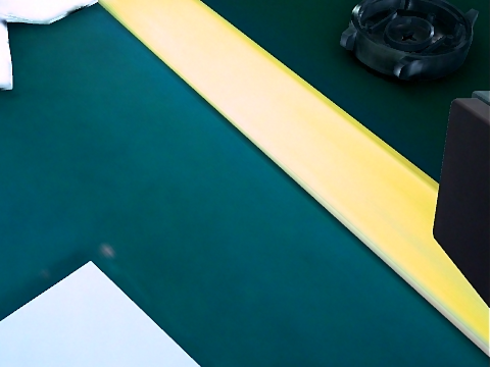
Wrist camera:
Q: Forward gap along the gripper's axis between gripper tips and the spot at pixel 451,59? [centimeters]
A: 19.3 centimeters
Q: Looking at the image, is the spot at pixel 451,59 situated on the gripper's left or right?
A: right
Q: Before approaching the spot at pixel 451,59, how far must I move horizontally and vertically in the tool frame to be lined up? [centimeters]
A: right by 11.2 centimeters, then down by 2.4 centimeters
